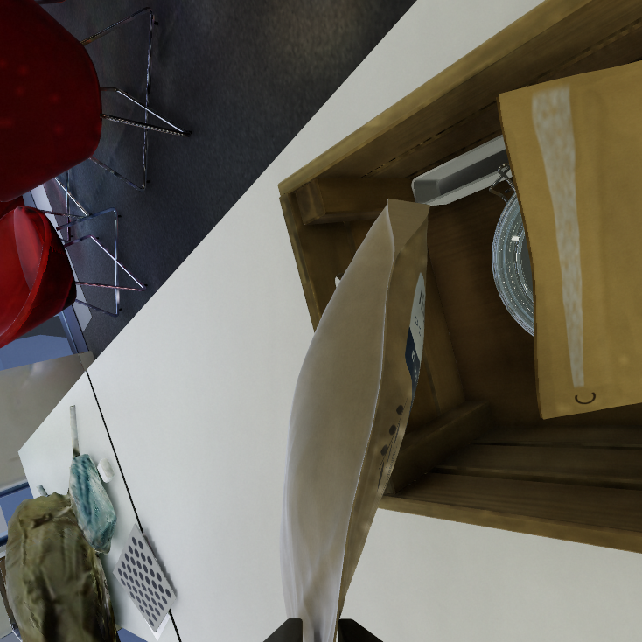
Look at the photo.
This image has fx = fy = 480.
how far away is the paper bag seen at 375,400 from the camera in this shot 13.6 cm
how far away is pixel 15,38 from the camera in this shot 147.9 cm
how far away is the tub chair seen at 6,115 from the camera in this shot 149.1 cm
